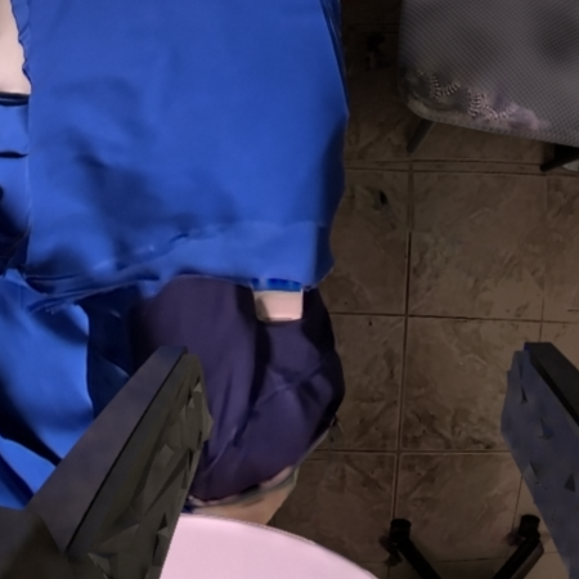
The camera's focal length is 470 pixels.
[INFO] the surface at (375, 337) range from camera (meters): 1.08
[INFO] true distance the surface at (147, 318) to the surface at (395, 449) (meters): 0.95
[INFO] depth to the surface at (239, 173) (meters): 0.29
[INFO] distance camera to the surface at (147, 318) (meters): 0.29
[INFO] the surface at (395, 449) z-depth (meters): 1.09
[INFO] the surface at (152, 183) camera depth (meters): 0.29
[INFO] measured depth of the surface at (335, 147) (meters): 0.29
